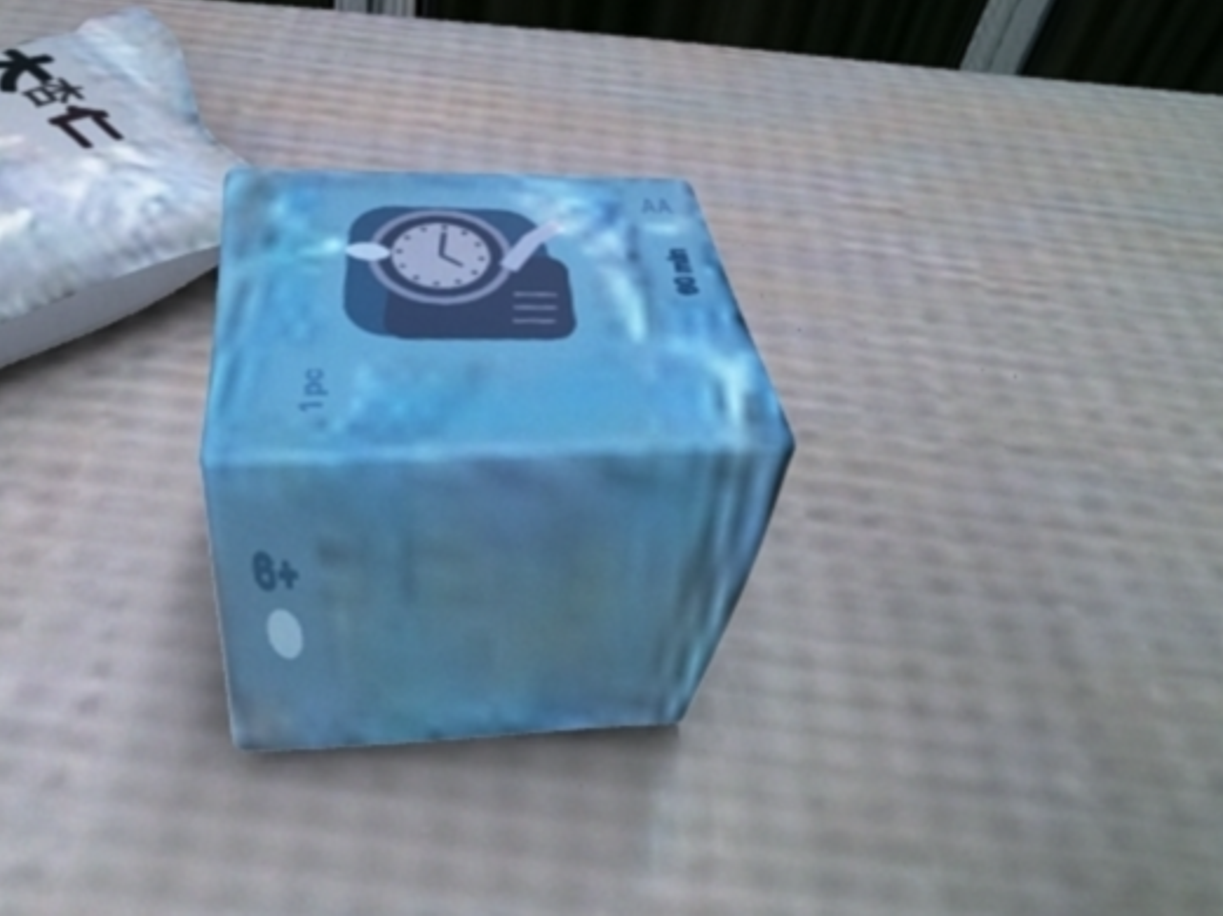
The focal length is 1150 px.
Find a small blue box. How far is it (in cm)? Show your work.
Pixel: (409, 461)
Edges: (199, 459), (790, 459)
Size in pixels = 790 - 199 = 591 px
Real size ~ 8.4 cm
Depth = focal length * real size / size in pixels = 1150 * 8.4 / 591 = 16.3 cm
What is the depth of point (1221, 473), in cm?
28.8
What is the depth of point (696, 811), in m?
0.213
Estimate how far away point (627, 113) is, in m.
0.381
